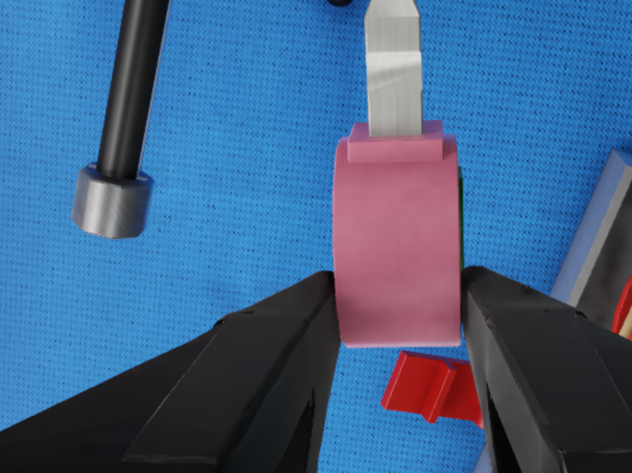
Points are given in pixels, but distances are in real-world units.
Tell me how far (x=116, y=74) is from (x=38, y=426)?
0.30 meters

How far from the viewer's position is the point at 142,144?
1.305 ft

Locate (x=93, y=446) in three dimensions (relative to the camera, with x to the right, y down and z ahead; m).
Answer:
(-0.020, 0.019, 0.097)

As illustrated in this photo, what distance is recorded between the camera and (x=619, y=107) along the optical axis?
17.87 inches

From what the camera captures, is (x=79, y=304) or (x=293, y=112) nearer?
(x=293, y=112)

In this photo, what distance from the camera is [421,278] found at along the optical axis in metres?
0.15

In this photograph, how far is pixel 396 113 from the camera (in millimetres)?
158

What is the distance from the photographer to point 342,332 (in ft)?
0.53

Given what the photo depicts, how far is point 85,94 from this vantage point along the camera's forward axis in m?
0.48

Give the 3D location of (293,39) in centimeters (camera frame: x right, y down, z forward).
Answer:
(-1.0, -8.4, 46.5)

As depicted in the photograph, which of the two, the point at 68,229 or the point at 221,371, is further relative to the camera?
the point at 68,229

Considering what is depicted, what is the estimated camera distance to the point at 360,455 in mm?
507

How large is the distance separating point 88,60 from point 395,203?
0.35m

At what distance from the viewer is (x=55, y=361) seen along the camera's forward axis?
515 mm

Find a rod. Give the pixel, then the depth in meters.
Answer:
[146,6], 0.377 meters

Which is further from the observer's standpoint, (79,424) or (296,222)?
(296,222)

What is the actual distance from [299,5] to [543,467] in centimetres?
38.5

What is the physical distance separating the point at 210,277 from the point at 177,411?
393 mm
